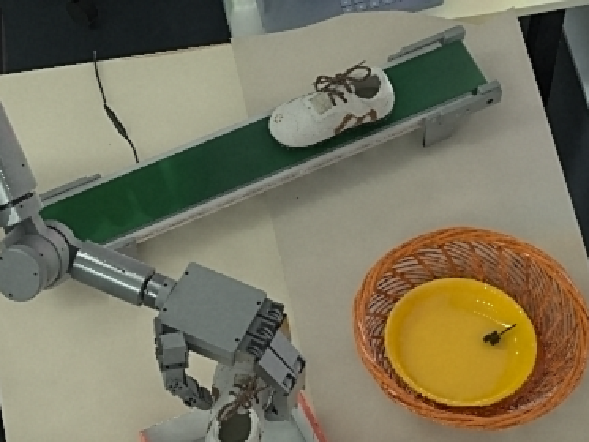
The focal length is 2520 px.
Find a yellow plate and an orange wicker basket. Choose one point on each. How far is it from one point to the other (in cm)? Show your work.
Yellow plate: at (457, 373), depth: about 327.7 cm
Orange wicker basket: at (483, 417), depth: about 323.3 cm
Gap across the image: about 6.5 cm
Depth gap = 327.7 - 323.3 = 4.4 cm
Total distance = sqrt(gap across the image^2 + depth gap^2) = sqrt(6.5^2 + 4.4^2) = 7.8 cm
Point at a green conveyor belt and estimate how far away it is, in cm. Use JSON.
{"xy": [128, 202], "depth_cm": 333.9}
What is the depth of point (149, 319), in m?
3.338
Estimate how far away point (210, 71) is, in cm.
351.9
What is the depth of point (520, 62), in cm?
352.0
